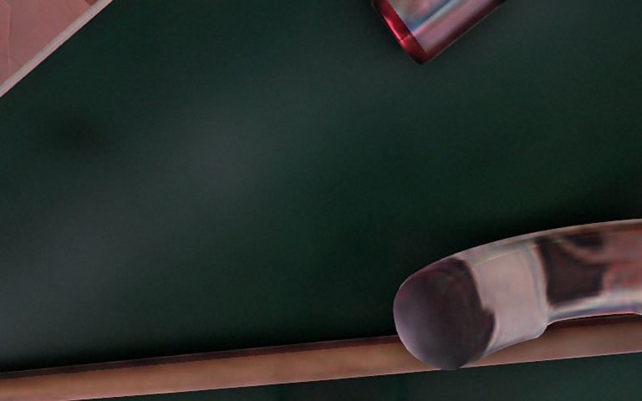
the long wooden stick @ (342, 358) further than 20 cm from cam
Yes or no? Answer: no
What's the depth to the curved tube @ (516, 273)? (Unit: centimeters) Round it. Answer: 7 cm
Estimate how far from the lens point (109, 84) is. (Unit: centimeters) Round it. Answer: 7 cm
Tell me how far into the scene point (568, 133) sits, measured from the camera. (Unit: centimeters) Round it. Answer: 8 cm
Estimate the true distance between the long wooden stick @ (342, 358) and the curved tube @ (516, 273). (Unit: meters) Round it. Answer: 0.04 m
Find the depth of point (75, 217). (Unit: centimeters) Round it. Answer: 8 cm
